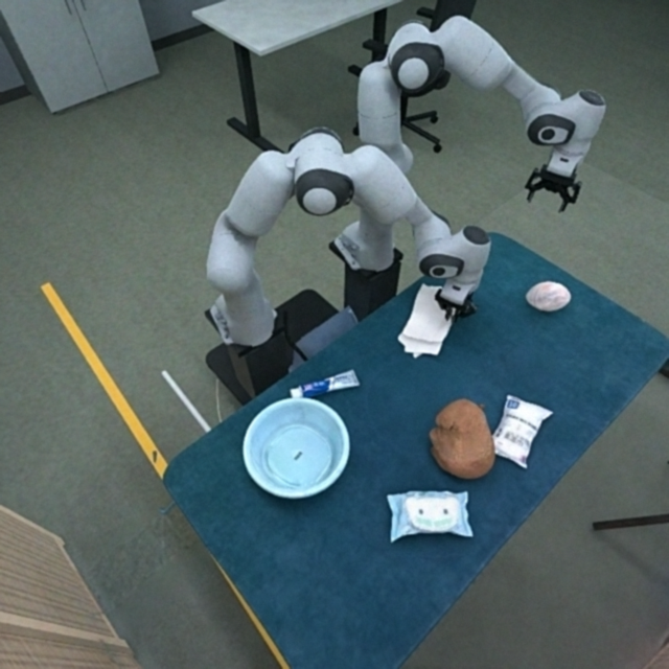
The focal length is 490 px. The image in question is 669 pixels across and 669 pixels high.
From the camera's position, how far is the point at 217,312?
60.22 inches

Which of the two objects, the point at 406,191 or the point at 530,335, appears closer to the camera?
the point at 406,191

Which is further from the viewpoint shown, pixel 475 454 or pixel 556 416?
pixel 556 416

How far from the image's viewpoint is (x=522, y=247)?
68.32 inches

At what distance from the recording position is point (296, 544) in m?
1.149

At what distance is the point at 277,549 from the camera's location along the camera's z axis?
114.2 centimetres

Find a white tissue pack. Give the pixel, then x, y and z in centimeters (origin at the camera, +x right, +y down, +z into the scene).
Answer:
[523,424], at (50.1, 24.0, 128.8)

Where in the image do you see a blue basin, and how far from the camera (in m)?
(283, 434), 1.309 m

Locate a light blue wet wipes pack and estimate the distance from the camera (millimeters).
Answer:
(405, 521), 1142 millimeters

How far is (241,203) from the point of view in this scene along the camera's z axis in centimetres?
107.0

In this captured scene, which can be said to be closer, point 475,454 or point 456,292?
point 475,454

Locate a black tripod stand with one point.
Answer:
(602, 525)

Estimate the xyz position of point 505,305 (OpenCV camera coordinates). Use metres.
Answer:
(0.555, -0.093, 1.576)

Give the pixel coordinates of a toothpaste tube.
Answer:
(349,381)

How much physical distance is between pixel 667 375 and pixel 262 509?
2.058 m

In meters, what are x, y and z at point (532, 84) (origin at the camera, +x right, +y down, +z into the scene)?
(0.516, -0.652, 1.264)

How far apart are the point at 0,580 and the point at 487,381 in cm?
134.9

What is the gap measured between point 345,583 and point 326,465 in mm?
279

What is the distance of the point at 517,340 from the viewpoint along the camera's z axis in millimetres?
1495

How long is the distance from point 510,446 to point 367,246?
747 millimetres

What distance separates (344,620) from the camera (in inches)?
41.61

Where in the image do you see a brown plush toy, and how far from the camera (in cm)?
(461,452), 116.0 cm

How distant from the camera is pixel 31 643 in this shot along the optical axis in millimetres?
1068
